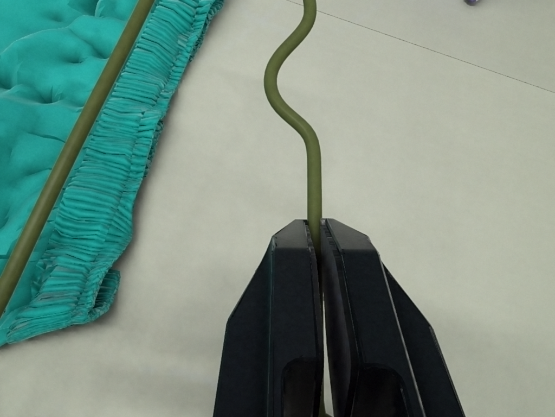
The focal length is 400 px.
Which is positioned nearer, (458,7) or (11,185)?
(11,185)

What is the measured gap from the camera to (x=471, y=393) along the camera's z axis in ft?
0.644

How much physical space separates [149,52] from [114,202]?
100 millimetres

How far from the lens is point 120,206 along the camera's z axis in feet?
0.637

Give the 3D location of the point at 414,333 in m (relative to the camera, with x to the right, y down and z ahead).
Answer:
(0.024, 0.021, 0.068)

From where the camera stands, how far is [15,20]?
0.230 meters

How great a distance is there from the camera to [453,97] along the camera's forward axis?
28.2 cm

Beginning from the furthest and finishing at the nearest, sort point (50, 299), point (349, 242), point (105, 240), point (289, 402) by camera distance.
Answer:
point (105, 240) → point (50, 299) → point (349, 242) → point (289, 402)

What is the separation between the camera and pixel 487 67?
302 millimetres

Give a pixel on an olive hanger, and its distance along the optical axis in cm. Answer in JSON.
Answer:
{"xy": [116, 64], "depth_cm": 11.7}

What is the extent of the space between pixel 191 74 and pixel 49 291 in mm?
152

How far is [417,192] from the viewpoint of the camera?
0.242m

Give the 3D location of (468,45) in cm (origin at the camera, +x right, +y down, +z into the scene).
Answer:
(14.9, -12.8, 30.9)

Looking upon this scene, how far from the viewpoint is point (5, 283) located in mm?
102

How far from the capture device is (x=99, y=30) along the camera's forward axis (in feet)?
0.756

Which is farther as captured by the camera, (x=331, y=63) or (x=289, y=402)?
(x=331, y=63)

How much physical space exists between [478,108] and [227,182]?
18.9 centimetres

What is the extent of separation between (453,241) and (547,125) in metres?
0.134
